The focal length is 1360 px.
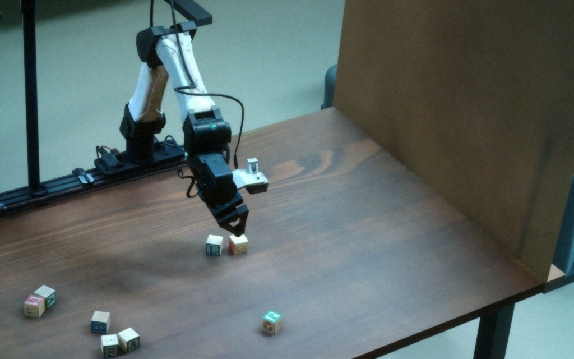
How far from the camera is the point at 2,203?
114.15 inches

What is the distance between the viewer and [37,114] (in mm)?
2848

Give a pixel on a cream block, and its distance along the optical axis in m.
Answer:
(38, 308), 2.610 m

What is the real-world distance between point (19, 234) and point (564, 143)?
113.2cm

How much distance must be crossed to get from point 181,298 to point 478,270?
0.62m

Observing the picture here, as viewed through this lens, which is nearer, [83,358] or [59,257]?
[83,358]

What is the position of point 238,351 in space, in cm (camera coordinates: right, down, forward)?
(-9.2, 32.6, 257.3)

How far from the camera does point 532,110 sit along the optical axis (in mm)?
2727

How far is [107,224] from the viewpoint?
289.4cm

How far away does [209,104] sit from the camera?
262.9 cm

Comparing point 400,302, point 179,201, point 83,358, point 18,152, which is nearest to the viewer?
point 83,358

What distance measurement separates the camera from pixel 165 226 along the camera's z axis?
2.90 m

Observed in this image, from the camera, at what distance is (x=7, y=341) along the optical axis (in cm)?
256.0

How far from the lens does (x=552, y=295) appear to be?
3.99 metres

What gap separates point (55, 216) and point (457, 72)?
2.996 feet

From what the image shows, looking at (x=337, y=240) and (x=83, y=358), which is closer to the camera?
(x=83, y=358)

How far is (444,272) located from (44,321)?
0.82 metres

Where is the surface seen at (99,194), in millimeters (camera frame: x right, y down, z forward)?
(-412, 33, 2985)
